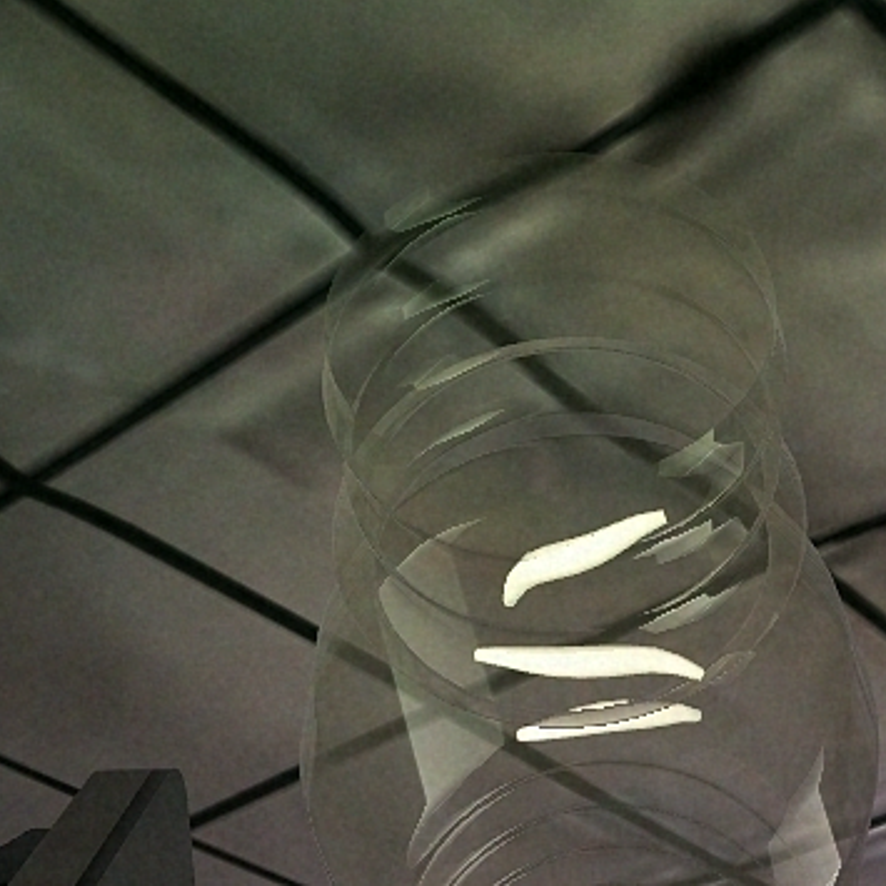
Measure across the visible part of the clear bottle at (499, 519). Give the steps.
Physical size ≈ 2.8 cm
Opposite edges: (331, 519), (805, 519)
Size in pixels = 805 − 331 = 474 px
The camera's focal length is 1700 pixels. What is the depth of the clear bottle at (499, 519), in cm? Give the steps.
Distance from the camera = focal length × physical size / size in pixels = 1700 × 2.8 / 474 = 10.0 cm
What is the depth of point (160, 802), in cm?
14.1
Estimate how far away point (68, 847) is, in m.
0.129
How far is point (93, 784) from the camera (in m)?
0.141
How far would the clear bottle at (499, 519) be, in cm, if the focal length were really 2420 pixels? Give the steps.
Distance from the camera = focal length × physical size / size in pixels = 2420 × 2.8 / 474 = 14.3 cm
